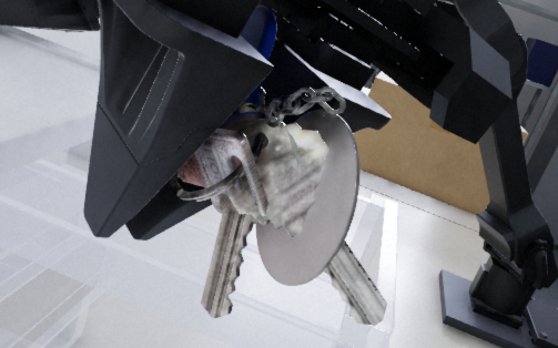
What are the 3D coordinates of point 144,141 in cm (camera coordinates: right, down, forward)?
(-3.0, -0.7, 12.7)

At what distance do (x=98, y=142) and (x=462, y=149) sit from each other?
3.675 feet

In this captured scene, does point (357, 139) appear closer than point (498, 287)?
No

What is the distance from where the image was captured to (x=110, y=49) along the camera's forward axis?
0.138 metres

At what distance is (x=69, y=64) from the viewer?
0.393 m

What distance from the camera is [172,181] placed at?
143 mm

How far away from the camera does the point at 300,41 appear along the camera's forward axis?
0.488 ft

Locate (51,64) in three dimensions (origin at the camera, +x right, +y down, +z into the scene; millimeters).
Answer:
(-151, -73, 379)

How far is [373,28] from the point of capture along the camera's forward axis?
0.144m

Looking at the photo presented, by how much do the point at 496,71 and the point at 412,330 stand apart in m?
0.561

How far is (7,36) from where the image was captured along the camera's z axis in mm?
408

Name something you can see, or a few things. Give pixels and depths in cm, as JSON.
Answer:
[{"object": "keys", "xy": [311, 202], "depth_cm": 13.0}]

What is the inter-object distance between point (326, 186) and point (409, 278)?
72.2 cm

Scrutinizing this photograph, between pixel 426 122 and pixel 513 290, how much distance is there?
52.3 cm

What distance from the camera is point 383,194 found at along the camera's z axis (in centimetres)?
114.0

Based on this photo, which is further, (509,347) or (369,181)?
(369,181)

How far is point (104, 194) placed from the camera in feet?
0.482

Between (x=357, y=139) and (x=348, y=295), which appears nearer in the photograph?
(x=348, y=295)
